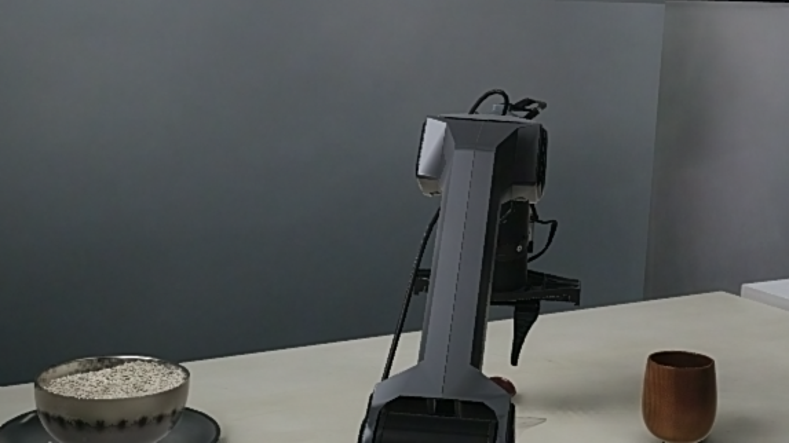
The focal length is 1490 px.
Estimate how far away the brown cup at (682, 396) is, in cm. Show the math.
Actual size ~ 7.3 cm
Edges: (641, 396), (717, 396)
Size in the image = 717 - 641 = 76 px
Depth = focal length * actual size / size in the image = 1490 * 7.3 / 76 = 143.1 cm
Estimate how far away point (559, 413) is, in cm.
152.3
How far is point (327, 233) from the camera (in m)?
2.04
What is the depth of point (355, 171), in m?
2.05
